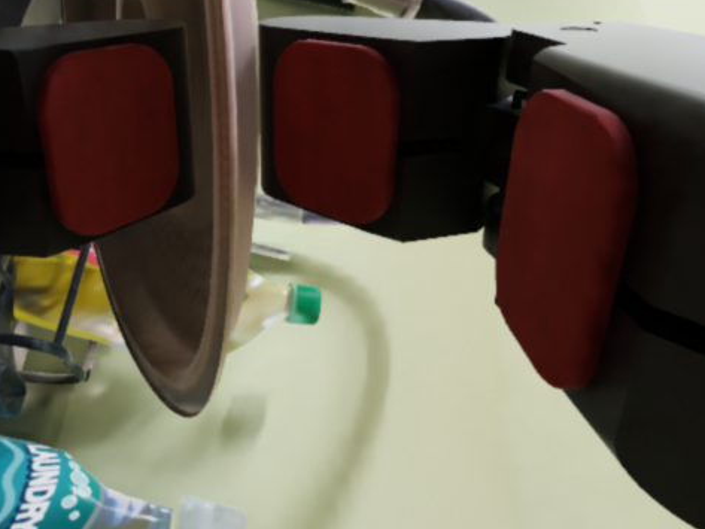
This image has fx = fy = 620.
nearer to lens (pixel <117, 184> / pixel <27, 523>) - pixel <117, 184>
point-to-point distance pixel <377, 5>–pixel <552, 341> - 29.4 centimeters
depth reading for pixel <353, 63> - 11.0 centimeters
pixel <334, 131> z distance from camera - 11.9 centimeters
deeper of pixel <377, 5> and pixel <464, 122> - pixel <377, 5>
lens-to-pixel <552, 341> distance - 8.0 centimeters
